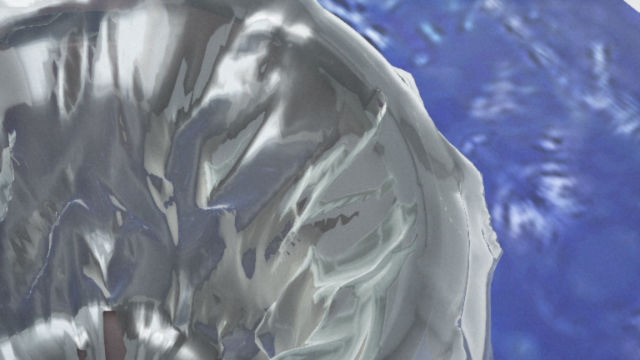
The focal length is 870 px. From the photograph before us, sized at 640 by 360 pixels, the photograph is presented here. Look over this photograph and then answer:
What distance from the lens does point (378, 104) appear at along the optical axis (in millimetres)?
289

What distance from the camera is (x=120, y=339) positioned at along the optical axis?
0.482 m

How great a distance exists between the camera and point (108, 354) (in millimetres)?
475

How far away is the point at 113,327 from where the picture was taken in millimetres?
485

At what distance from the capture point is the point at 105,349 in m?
0.477

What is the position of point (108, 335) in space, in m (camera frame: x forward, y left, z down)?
(0.481, 0.117, 0.086)

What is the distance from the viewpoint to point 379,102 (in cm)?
28.9

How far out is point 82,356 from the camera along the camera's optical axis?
47.2 cm

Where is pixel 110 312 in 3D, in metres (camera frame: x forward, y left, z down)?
(0.489, 0.117, 0.075)

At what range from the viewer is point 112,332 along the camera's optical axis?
0.483 meters

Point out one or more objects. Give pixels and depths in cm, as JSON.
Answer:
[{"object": "waste bin", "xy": [116, 349], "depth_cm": 47.8}]

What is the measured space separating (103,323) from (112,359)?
0.072 ft
